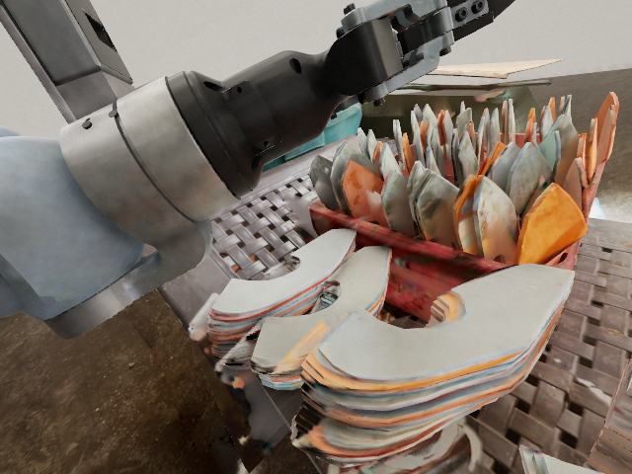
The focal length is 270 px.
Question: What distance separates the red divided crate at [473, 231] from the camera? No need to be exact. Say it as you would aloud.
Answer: Twenty-six centimetres

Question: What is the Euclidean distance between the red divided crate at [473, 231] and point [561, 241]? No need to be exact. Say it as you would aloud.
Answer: Seven centimetres

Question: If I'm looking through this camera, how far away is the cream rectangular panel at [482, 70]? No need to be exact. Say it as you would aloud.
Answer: Sixty-three centimetres

